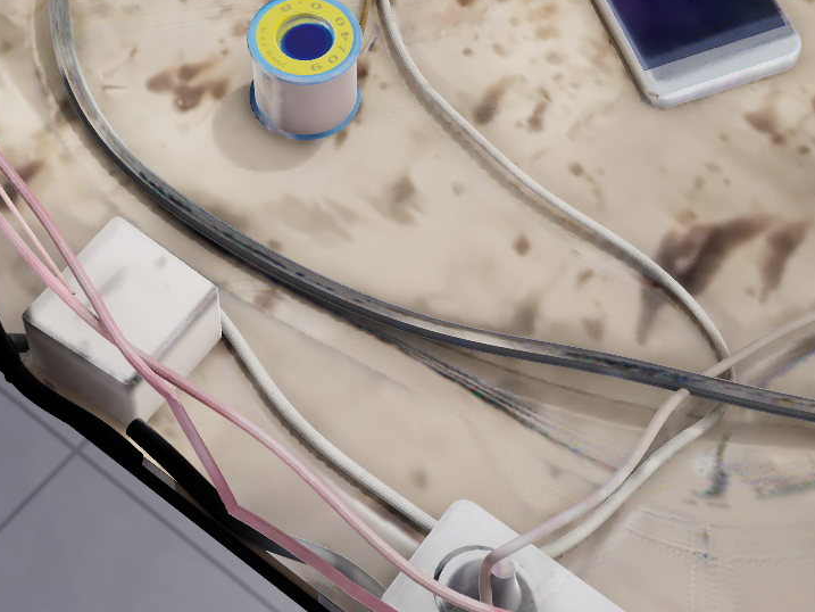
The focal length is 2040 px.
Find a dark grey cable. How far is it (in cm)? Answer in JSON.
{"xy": [782, 402], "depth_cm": 78.7}
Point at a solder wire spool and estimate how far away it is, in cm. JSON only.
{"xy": [304, 44], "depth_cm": 85.9}
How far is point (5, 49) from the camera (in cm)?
90.8
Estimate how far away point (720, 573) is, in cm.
76.6
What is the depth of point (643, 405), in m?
0.81
